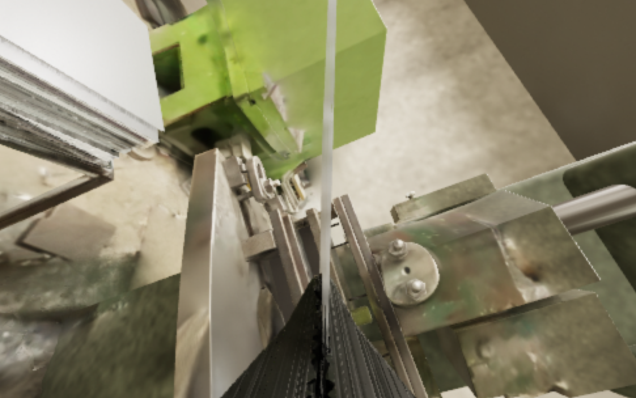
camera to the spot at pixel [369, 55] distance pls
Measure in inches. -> about 46.0in
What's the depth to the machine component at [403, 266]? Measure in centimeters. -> about 42.9cm
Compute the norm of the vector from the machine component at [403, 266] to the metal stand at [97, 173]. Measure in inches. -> about 26.8in
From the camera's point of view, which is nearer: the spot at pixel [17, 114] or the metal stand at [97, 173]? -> the spot at pixel [17, 114]
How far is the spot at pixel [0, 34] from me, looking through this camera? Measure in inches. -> about 10.6in
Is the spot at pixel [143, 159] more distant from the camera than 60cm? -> yes
